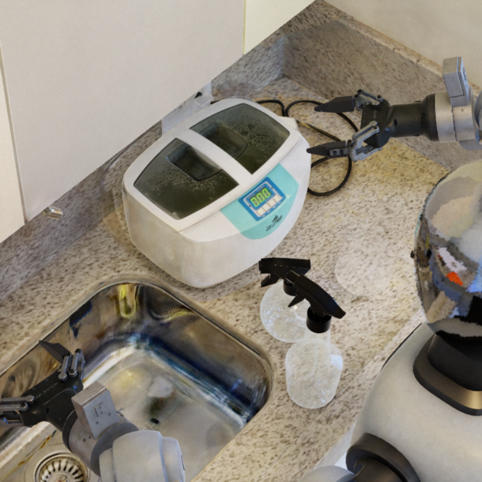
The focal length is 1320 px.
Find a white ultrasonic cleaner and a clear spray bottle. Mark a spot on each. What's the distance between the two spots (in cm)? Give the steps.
White ultrasonic cleaner: at (233, 227), depth ≈ 197.1 cm
Clear spray bottle: at (319, 356), depth ≈ 187.1 cm
Difference across the image ≈ 22.3 cm
Depth difference = 197.1 − 187.1 = 10.0 cm
Total distance = √(difference across the image² + depth difference²) = √(22.3² + 10.0²) = 24.4 cm
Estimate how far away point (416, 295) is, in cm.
210.2
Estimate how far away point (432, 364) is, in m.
1.448
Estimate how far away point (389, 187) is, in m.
2.250
